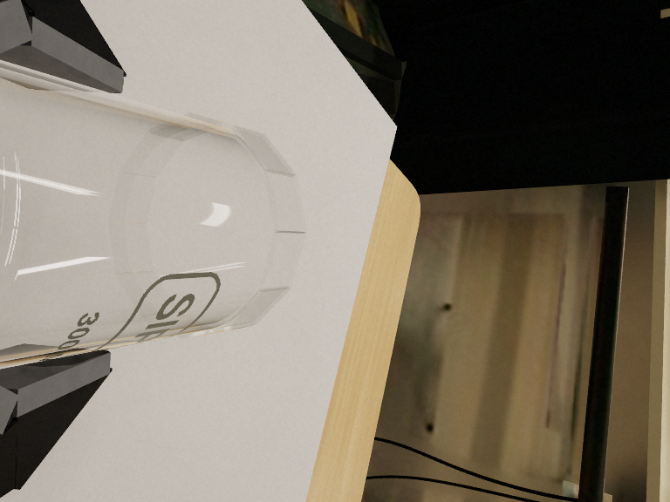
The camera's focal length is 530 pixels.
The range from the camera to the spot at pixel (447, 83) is 139 centimetres.
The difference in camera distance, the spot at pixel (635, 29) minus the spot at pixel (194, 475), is 88 centimetres.
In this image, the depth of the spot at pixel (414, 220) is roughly 50 centimetres.
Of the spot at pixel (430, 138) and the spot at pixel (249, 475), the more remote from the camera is the spot at pixel (430, 138).
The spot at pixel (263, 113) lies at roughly 30 centimetres from the camera.
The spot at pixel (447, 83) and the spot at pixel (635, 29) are 44 centimetres apart.
